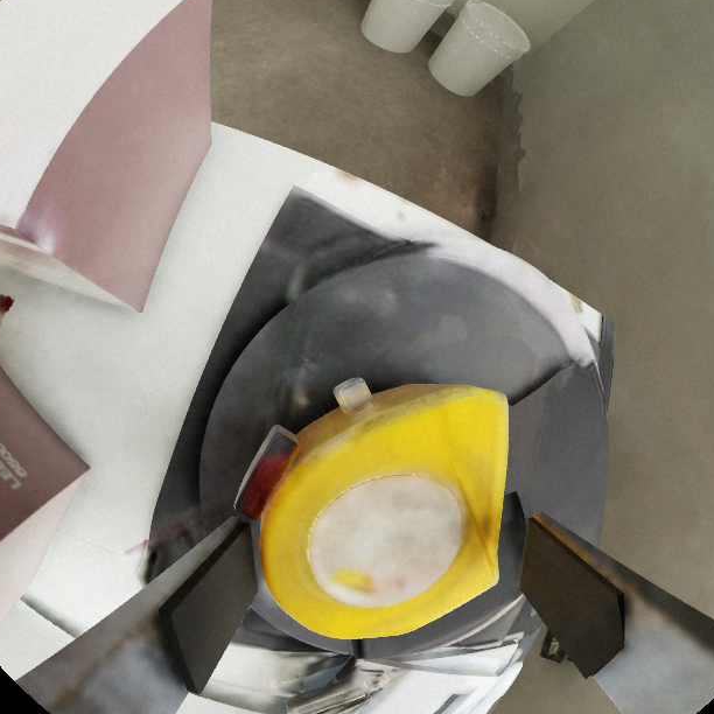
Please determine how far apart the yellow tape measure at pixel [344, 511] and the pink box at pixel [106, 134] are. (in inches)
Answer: Approximately 4.5 in
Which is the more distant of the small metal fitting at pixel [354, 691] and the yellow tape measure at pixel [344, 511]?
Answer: The small metal fitting
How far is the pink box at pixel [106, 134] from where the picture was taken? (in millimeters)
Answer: Approximately 54 mm
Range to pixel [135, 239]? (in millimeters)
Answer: Approximately 96 mm
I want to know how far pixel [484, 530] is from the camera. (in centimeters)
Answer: Approximately 10.4 cm
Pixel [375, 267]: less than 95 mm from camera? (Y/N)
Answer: N
